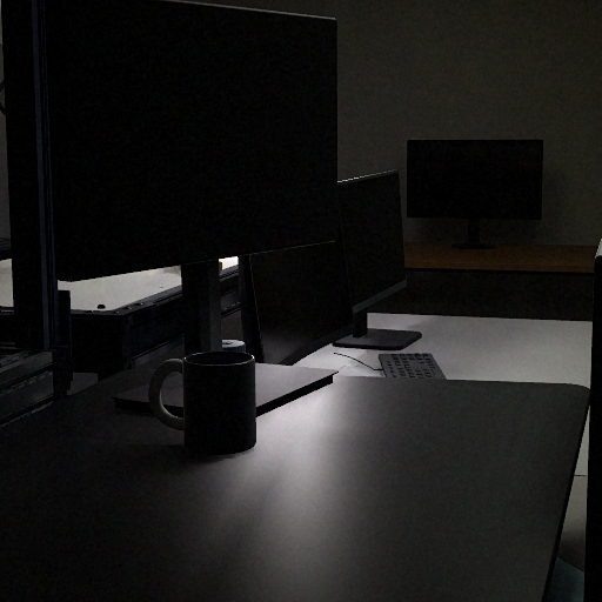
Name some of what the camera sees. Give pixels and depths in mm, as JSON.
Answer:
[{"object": "mug", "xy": [222, 430], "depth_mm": 1259}, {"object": "monitor", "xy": [176, 141], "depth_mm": 1426}]

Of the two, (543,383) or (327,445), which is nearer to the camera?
(327,445)

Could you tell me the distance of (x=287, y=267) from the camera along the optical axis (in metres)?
2.222

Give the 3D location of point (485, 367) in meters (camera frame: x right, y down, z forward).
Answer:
(0.418, 0.151, 2.597)

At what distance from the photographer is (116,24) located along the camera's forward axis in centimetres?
132.8

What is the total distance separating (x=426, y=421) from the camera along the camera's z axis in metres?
1.402

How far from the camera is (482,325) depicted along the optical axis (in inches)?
123.38

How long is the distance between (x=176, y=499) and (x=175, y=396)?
0.366 m

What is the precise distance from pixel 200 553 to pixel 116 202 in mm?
516

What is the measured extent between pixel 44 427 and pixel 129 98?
0.410 metres

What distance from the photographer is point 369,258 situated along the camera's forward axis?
2.861 m

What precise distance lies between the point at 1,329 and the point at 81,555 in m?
0.988

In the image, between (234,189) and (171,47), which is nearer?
(171,47)

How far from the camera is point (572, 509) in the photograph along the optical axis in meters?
1.645

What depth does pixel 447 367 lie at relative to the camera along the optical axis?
2.600m

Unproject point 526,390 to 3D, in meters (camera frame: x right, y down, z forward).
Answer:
(0.306, 0.122, 1.556)

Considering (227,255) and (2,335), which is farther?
(2,335)

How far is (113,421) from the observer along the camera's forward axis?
1415 millimetres
